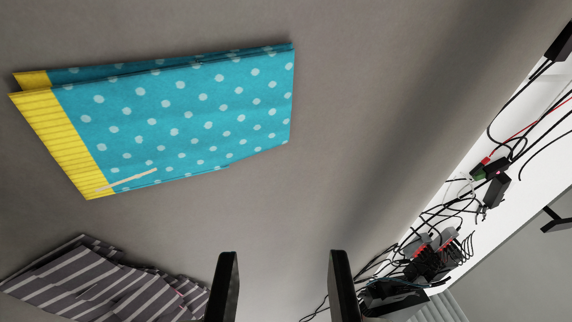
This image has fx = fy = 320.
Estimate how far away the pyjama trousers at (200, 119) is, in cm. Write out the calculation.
Real size ≈ 24.8 cm
Endpoints: (39, 137), (291, 110)
Size in pixels = √((291 - 39)² + (137 - 110)²) = 253 px
Depth = focal length × real size / size in pixels = 320 × 24.8 / 253 = 31.4 cm
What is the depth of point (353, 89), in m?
0.408
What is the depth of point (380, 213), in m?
0.690
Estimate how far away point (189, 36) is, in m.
0.295
